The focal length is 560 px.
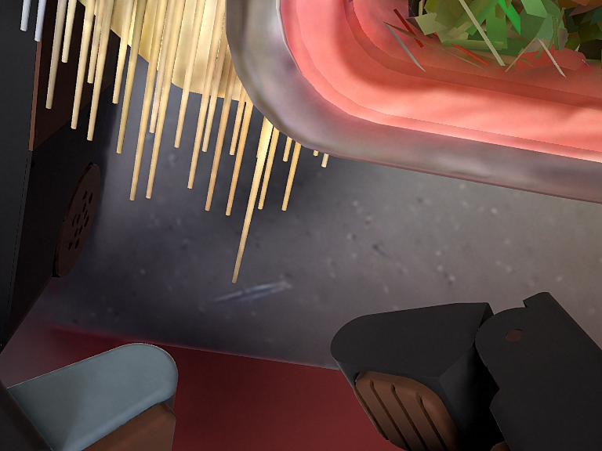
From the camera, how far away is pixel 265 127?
14.5 centimetres

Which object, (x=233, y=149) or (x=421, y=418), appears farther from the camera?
(x=233, y=149)

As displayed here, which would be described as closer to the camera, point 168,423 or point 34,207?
point 168,423

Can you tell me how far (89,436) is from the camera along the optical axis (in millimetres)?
80

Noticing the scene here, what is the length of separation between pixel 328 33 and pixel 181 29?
0.210 ft

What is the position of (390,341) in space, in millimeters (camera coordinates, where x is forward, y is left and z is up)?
(90, -15, -19)

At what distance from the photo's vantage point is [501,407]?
69 mm

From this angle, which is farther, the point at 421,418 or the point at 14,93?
the point at 14,93

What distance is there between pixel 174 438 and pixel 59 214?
1.849ft

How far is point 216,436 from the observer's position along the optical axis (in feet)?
3.227

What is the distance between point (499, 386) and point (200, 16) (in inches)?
4.14

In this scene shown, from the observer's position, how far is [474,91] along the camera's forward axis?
0.290 ft

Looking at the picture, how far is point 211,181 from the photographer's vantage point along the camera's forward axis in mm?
153

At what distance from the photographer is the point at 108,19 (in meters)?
0.134

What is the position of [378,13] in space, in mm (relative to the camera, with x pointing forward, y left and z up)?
(96, -13, 37)

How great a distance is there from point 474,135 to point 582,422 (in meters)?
0.048

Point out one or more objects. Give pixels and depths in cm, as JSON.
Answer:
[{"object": "bamboo skewer", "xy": [255, 184], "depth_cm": 15.3}]

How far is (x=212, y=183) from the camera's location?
15.3 cm
